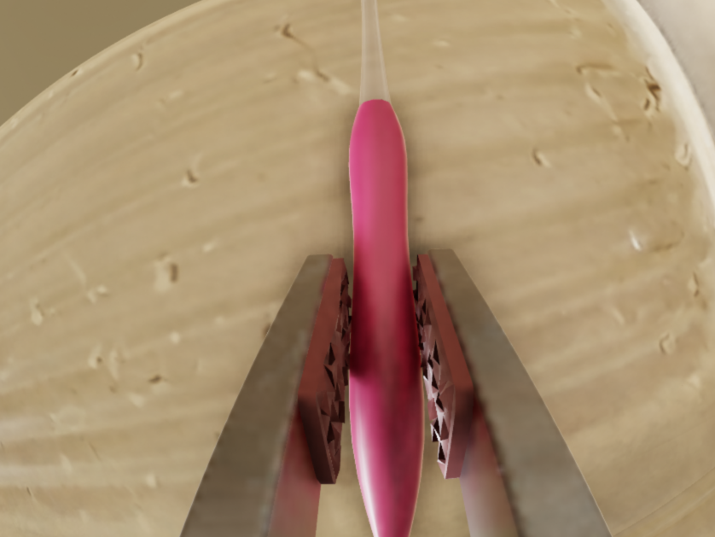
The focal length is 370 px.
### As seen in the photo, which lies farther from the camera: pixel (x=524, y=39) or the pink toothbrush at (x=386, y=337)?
pixel (x=524, y=39)

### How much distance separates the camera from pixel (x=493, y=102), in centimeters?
Pixel (x=493, y=102) sits about 9.5 centimeters away.

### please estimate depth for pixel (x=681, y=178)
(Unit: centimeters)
Close to 8.8 centimeters.

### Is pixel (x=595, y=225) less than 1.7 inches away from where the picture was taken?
no

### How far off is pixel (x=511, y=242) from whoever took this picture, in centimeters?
I'd say 9.1 centimeters.

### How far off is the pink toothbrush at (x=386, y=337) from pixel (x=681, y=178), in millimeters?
My estimate is 116 millimeters.

